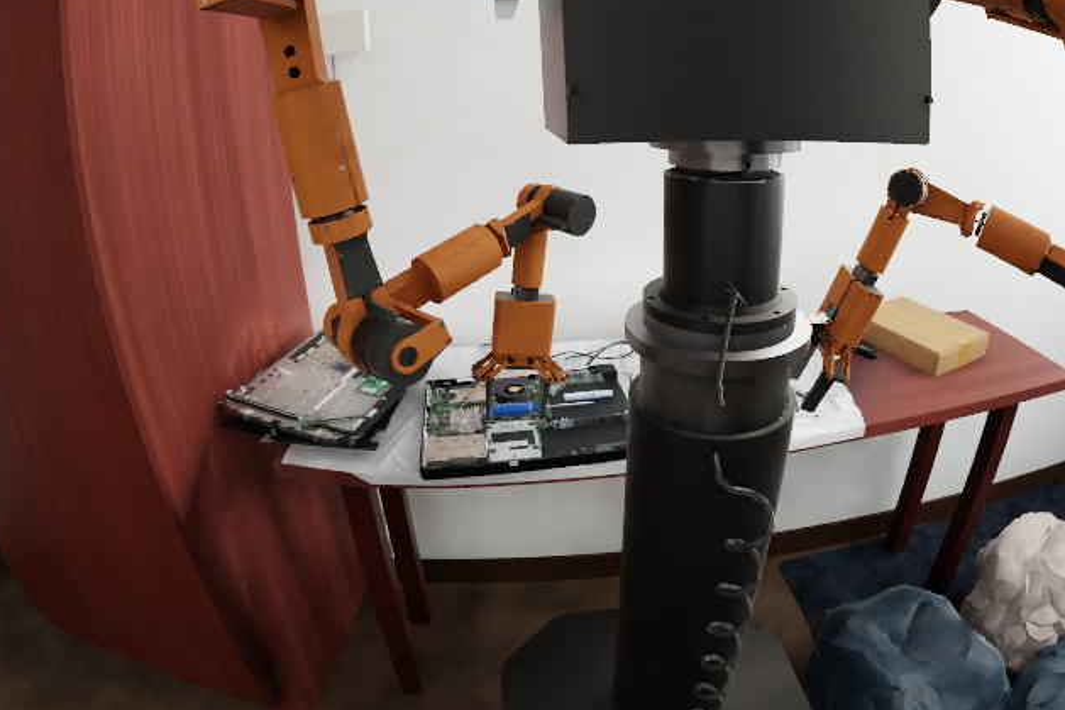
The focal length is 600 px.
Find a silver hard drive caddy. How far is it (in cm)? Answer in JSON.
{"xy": [502, 443], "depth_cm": 85.0}
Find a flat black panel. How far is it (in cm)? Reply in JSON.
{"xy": [283, 432], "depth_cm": 88.2}
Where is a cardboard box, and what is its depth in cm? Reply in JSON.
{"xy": [932, 343], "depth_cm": 97.4}
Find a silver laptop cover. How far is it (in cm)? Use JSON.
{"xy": [290, 377], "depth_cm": 97.7}
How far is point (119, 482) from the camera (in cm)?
85.3
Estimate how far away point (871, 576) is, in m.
1.335
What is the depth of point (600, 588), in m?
1.464
